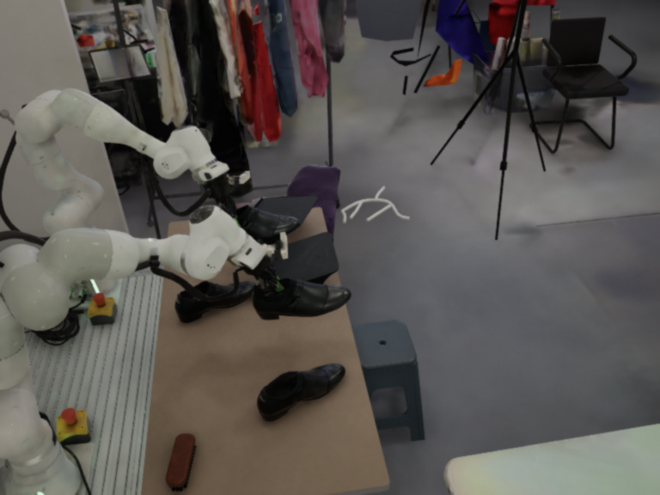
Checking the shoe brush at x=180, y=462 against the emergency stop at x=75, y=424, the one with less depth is the shoe brush.
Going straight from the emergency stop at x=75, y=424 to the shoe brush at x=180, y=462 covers 1.4 feet.
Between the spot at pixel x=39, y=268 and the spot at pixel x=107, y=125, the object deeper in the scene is the spot at pixel x=107, y=125.
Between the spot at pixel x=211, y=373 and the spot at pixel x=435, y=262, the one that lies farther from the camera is the spot at pixel x=435, y=262.
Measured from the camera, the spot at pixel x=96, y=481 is 5.3 feet away.
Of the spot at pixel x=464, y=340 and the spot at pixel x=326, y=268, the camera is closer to the spot at pixel x=326, y=268.
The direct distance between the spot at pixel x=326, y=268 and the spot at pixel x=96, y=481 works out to 2.9 feet.
